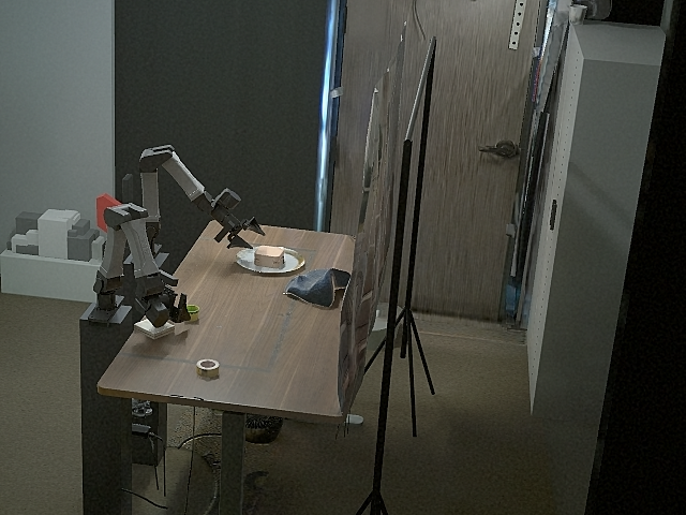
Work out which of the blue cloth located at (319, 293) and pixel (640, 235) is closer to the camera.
pixel (640, 235)
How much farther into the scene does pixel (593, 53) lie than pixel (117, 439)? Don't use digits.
sixty-nine centimetres
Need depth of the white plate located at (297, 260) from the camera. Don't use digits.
four hundred fifty-five centimetres
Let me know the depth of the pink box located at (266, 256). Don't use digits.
four hundred forty-five centimetres
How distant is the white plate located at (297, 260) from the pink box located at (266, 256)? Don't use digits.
fifteen centimetres
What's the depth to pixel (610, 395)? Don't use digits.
three hundred nineteen centimetres
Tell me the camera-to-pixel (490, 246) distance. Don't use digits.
five hundred ninety-nine centimetres
